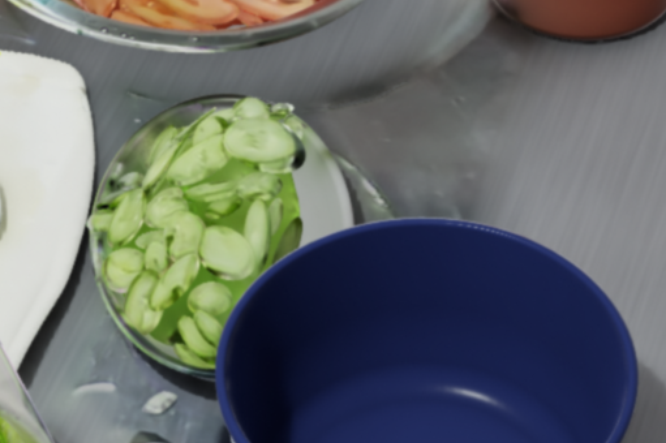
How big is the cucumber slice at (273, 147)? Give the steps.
Real span ≈ 4.3 cm
Edge pixels: (225, 130), (304, 159)
Apparent span = √((304 − 225)² + (159 − 130)²) = 84 px
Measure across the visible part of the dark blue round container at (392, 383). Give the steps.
Real span ≈ 18.8 cm
Edge pixels: (221, 415), (632, 415)
Apparent span = 632 − 221 = 411 px
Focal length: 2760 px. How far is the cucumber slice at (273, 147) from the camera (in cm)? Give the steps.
Depth = focal length × real span / apparent span = 2760 × 4.3 / 84 = 141.3 cm
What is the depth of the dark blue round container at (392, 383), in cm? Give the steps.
Depth = focal length × real span / apparent span = 2760 × 18.8 / 411 = 126.2 cm
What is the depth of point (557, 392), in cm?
134.3
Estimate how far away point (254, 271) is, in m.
1.371
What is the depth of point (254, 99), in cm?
143.2
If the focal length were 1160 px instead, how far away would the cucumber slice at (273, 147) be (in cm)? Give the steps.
Depth = focal length × real span / apparent span = 1160 × 4.3 / 84 = 59.4 cm
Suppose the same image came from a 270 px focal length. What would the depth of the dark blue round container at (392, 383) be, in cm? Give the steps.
Depth = focal length × real span / apparent span = 270 × 18.8 / 411 = 12.4 cm
